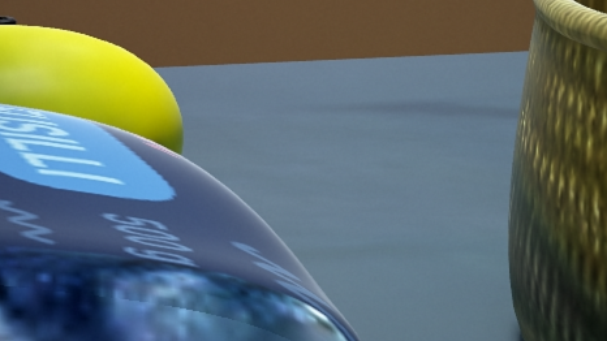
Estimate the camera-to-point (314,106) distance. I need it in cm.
87.9
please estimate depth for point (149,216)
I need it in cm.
46.2
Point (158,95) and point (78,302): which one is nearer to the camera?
point (78,302)
